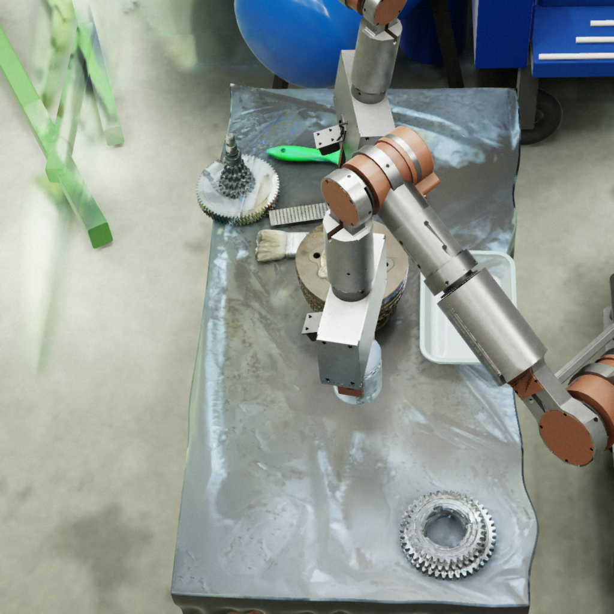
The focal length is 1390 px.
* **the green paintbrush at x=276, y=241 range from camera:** 1.8 m
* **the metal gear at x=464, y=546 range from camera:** 1.5 m
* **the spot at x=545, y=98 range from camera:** 2.7 m
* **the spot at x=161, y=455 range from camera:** 2.4 m
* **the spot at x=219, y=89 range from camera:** 2.9 m
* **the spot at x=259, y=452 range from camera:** 1.6 m
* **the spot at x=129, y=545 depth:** 2.3 m
